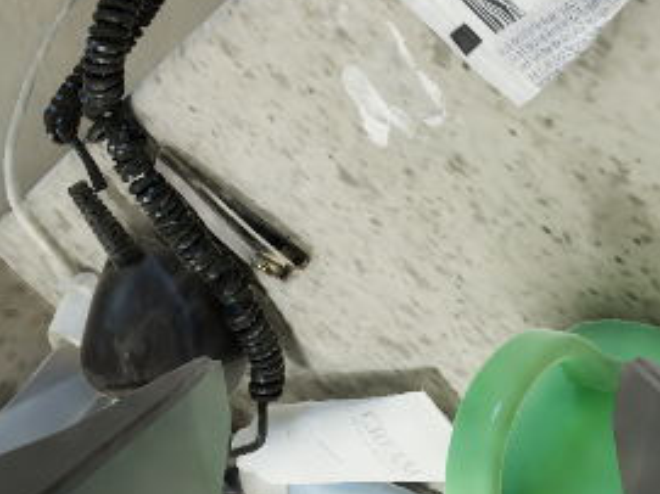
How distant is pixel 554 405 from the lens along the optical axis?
265 mm

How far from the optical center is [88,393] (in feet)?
1.494

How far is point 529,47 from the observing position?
0.728ft

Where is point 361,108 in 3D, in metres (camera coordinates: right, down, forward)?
(0.008, -0.034, 0.278)

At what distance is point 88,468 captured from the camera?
0.085m

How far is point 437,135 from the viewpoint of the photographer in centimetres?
27.2

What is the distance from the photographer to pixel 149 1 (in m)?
0.392

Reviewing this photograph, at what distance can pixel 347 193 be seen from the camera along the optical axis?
314mm

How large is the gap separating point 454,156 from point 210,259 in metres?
0.121

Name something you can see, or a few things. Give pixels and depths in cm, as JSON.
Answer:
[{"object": "small white scraps", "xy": [373, 86], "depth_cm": 27.0}, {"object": "metal nail clipper", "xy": [213, 210], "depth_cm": 34.6}]

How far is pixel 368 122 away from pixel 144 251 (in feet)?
0.456

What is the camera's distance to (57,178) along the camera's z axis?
16.53 inches

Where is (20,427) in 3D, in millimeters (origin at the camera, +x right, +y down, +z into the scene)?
(-115, 67, 442)
